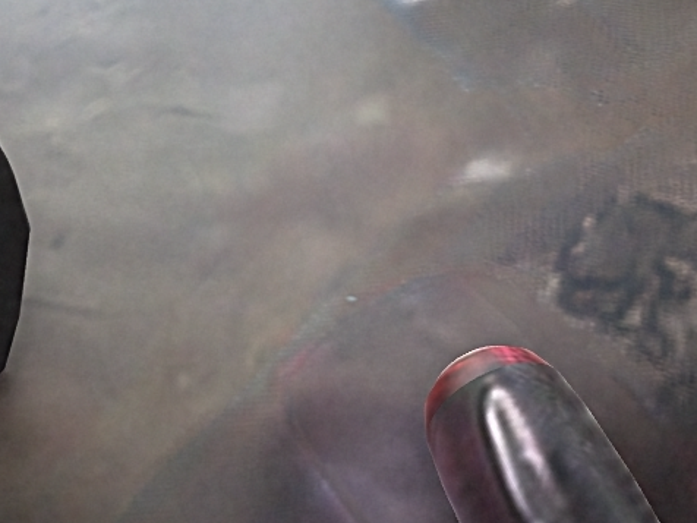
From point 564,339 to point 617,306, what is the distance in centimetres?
1.6

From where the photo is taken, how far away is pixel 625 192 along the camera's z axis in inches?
13.36

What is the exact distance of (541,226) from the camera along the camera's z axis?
332 millimetres

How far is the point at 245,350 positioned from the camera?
307 millimetres

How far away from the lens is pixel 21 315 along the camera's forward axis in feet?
1.04

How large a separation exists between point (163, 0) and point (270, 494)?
178mm

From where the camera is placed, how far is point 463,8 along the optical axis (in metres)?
0.39

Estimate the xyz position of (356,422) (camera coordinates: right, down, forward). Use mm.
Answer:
(2, 35, 292)

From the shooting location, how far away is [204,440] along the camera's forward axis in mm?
290

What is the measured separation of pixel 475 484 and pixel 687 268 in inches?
3.88

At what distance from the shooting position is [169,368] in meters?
0.30

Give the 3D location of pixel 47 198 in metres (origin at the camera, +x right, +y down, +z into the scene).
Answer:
(-0.077, -0.016, 0.343)

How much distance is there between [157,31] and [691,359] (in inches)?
7.13

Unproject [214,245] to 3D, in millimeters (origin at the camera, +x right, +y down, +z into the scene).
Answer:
(-33, -4, 330)

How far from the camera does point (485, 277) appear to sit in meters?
0.32

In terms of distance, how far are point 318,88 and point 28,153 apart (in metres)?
0.08

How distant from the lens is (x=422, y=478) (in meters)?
0.28

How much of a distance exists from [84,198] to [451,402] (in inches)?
5.01
